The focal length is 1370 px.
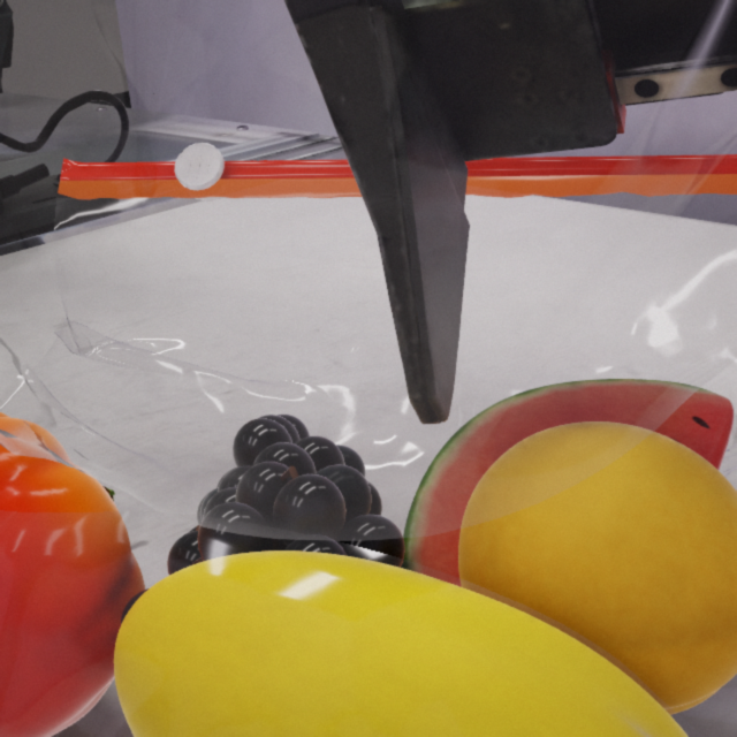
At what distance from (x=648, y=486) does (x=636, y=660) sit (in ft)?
0.106

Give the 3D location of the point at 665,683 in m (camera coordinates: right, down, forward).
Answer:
(0.056, 0.059, 0.257)

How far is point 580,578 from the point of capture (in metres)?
0.252

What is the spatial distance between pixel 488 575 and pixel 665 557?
0.112ft

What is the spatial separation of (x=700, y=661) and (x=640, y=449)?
0.041 meters

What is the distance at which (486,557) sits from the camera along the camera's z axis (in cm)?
26.5

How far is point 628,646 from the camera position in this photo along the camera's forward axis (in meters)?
0.252

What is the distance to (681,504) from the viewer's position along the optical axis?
257 mm

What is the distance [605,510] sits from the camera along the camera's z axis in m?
0.255

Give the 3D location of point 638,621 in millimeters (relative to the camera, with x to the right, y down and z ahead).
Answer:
(49, 46, 251)

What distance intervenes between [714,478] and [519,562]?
0.140 ft

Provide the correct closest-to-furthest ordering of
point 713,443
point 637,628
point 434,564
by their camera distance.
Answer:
point 637,628 < point 434,564 < point 713,443

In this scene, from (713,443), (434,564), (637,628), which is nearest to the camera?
(637,628)

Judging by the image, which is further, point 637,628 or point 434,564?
point 434,564

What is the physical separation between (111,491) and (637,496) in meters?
0.127

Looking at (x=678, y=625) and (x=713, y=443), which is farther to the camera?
(x=713, y=443)

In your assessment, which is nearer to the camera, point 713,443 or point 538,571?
point 538,571

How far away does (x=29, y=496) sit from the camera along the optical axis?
292 mm

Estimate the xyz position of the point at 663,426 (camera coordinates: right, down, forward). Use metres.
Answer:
(0.078, 0.015, 0.361)

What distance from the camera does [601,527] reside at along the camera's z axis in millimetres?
253

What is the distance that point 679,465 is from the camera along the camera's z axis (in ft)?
0.866

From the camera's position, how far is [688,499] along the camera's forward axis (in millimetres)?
258
